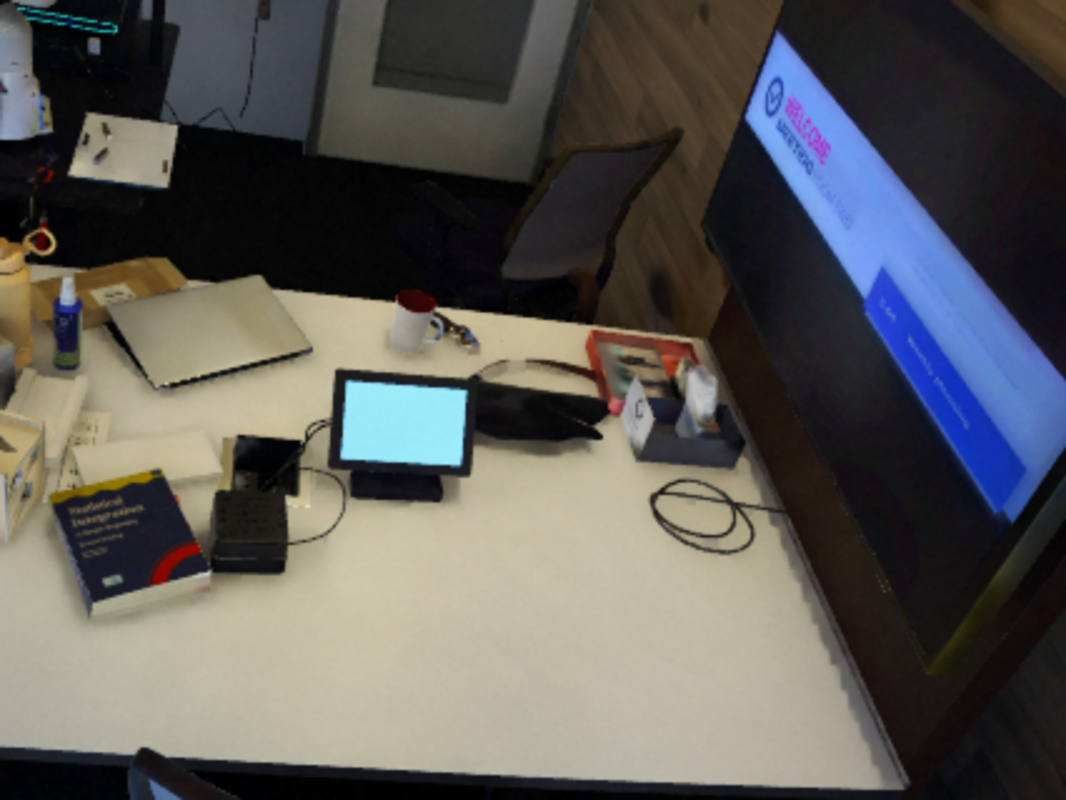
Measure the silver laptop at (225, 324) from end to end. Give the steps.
True size: about 33.8 cm
Opposite edges: (122, 350), (284, 310)
Apparent size = sqrt((284 - 122)^2 + (350 - 310)^2) = 167 px
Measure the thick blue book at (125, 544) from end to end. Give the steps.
True size: about 18.6 cm
Opposite edges: (67, 559), (189, 528)
Apparent size = sqrt((189 - 67)^2 + (559 - 528)^2) = 126 px
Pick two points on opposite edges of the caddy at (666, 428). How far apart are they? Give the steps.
True size: about 25.2 cm
Opposite edges: (621, 413), (740, 453)
Apparent size = sqrt((740 - 621)^2 + (453 - 413)^2) = 126 px
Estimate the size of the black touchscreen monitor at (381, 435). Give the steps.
True size: about 25.4 cm
Opposite edges: (330, 432), (472, 442)
Apparent size = sqrt((472 - 330)^2 + (442 - 432)^2) = 142 px
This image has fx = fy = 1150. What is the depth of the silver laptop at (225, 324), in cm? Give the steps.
Distance from the camera = focal length * true size / apparent size = 1150 * 33.8 / 167 = 232.8 cm
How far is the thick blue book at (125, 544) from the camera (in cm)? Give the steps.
Distance from the camera = focal length * true size / apparent size = 1150 * 18.6 / 126 = 169.8 cm
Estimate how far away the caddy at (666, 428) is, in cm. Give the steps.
Distance from the camera = focal length * true size / apparent size = 1150 * 25.2 / 126 = 230.0 cm
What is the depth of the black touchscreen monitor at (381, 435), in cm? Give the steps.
Distance from the camera = focal length * true size / apparent size = 1150 * 25.4 / 142 = 205.7 cm
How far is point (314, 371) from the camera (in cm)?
229.2
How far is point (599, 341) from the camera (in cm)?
258.0
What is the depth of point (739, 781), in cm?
173.5
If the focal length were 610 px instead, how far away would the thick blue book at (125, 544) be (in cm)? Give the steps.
Distance from the camera = focal length * true size / apparent size = 610 * 18.6 / 126 = 90.0 cm
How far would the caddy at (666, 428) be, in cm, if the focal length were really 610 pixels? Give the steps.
Distance from the camera = focal length * true size / apparent size = 610 * 25.2 / 126 = 122.0 cm
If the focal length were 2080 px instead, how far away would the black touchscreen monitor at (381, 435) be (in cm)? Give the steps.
Distance from the camera = focal length * true size / apparent size = 2080 * 25.4 / 142 = 372.1 cm
